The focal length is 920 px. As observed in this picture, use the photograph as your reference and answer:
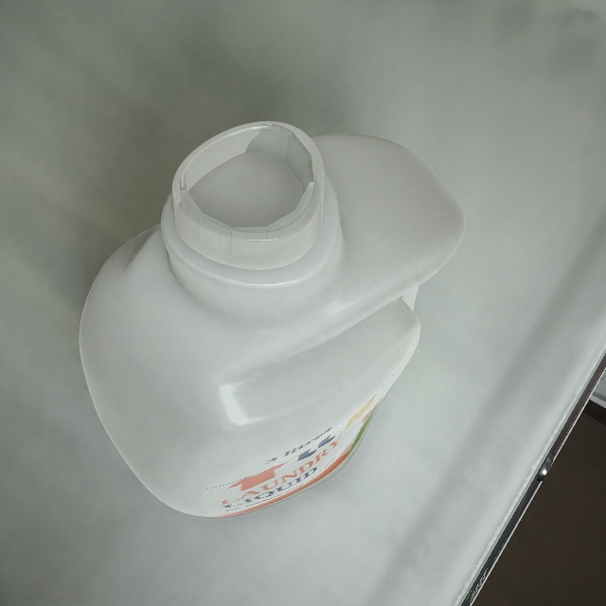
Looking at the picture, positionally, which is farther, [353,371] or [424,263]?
[353,371]

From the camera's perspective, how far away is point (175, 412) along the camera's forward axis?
0.341m

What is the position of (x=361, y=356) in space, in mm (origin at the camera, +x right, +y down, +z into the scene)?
(23, 21, 363)

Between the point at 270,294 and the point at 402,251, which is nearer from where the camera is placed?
the point at 270,294

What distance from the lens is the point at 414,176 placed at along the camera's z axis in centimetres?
36.1

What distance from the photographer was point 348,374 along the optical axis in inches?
14.09

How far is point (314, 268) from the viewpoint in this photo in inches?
11.44

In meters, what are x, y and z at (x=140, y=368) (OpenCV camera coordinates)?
(-0.061, 0.025, 0.342)

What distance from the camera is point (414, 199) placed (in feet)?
1.150

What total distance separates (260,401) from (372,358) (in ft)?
0.181

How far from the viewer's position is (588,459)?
66.81 inches

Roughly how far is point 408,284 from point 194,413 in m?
0.092

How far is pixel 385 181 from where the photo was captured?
1.141 feet

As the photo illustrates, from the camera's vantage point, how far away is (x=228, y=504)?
0.441m

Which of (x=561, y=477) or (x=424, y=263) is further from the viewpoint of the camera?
(x=561, y=477)

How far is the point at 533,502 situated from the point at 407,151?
1411mm

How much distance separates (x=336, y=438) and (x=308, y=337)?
129 mm
